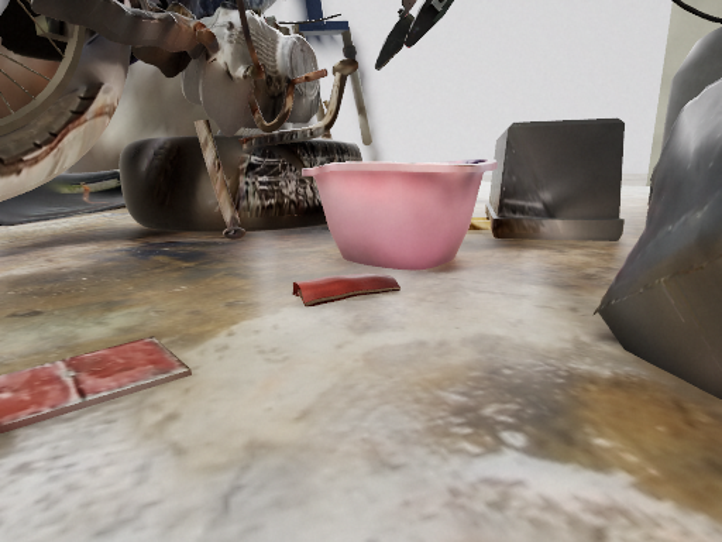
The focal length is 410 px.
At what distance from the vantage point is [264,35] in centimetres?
73.3

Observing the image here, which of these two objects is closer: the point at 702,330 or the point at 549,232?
the point at 702,330

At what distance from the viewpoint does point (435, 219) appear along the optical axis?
0.457 metres

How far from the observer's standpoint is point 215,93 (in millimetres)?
685

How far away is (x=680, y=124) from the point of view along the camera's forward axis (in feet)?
0.965

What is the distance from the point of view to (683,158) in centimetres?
25.7

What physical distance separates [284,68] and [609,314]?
710 mm

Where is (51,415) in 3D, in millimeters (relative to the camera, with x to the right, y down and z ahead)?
(-152, 71, 203)

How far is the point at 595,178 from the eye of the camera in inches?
25.55

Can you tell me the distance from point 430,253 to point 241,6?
45.3 centimetres

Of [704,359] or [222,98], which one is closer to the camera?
[704,359]

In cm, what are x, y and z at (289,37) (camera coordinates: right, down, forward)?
(-13.4, -43.8, 77.7)

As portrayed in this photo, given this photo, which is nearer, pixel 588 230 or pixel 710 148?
pixel 710 148

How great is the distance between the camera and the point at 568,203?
66.5 centimetres

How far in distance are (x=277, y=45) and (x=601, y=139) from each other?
1.901 feet

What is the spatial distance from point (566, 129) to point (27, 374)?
71.4 centimetres

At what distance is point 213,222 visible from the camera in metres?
0.799
